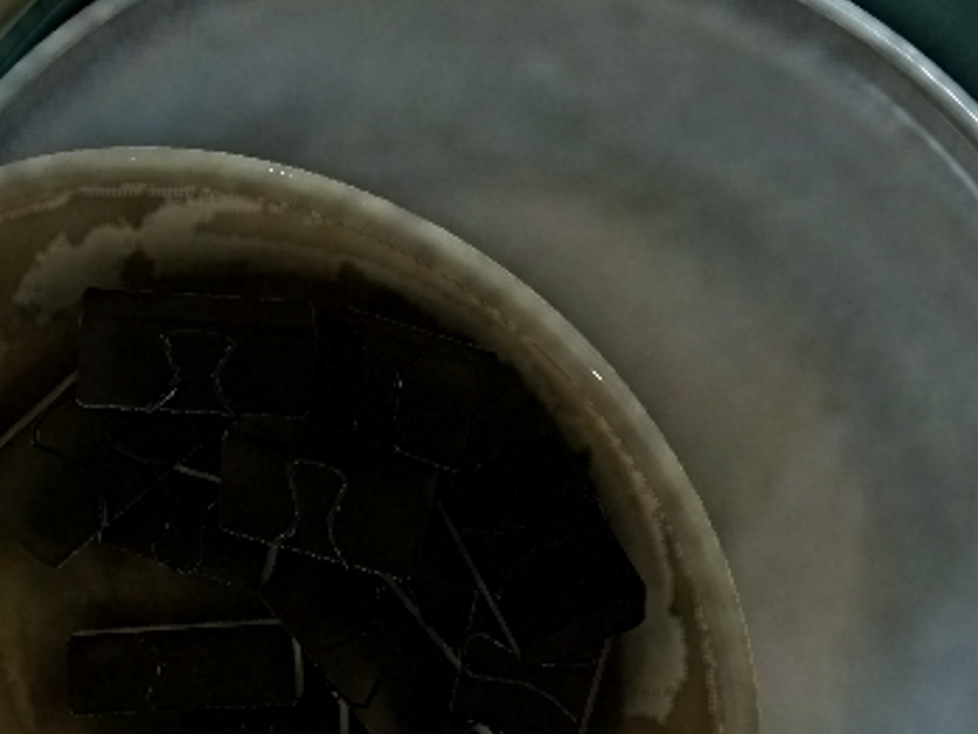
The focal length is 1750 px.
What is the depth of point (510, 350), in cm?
26.6
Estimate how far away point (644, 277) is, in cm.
28.5
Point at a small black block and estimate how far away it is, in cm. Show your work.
Pixel: (150, 367)
Endpoints: (78, 345), (314, 360)
Size in pixels = √((314 − 78)² + (360 − 345)²) = 236 px
True size ≈ 3.5 cm
Depth = focal length × true size / size in pixels = 1750 × 3.5 / 236 = 26.0 cm
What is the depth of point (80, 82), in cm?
28.3
